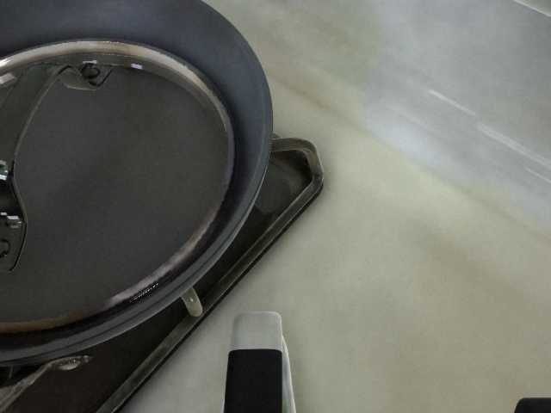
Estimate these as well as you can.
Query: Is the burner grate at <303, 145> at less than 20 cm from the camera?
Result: no
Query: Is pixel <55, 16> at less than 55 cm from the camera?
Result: yes
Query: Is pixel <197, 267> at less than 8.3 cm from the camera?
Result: no
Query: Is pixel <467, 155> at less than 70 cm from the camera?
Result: yes
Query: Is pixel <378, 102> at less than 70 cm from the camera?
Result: yes
